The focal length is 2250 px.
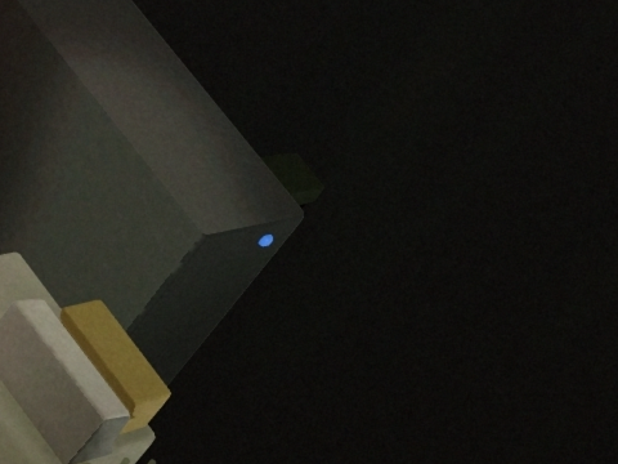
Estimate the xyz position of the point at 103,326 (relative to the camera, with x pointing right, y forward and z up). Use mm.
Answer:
(-160, 1755, -74)

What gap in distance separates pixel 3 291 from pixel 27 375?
0.119 meters

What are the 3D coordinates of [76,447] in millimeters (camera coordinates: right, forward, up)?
(-172, 1668, -160)

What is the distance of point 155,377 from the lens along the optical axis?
68.80 inches

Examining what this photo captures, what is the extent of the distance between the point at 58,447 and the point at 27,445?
0.023 m

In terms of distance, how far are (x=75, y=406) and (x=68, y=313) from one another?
10.2 cm

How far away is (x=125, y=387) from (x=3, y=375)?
0.093 metres

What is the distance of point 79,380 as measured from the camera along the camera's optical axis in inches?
65.56

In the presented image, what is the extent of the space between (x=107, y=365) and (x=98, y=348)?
17mm

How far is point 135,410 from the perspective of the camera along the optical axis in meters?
1.721

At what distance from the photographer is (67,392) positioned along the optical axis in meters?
1.668

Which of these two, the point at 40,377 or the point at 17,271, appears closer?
the point at 40,377

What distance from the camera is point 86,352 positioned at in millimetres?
1740

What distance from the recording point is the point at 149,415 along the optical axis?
1.752 metres

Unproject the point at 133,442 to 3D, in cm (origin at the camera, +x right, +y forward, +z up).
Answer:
(-13.7, 174.9, -16.4)

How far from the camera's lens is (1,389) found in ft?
5.584

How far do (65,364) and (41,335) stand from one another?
2.9cm

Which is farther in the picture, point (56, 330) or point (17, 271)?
point (17, 271)

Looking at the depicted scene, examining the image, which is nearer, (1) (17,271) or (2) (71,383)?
(2) (71,383)

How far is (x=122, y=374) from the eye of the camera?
172.7 cm

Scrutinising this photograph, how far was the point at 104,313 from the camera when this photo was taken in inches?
69.57
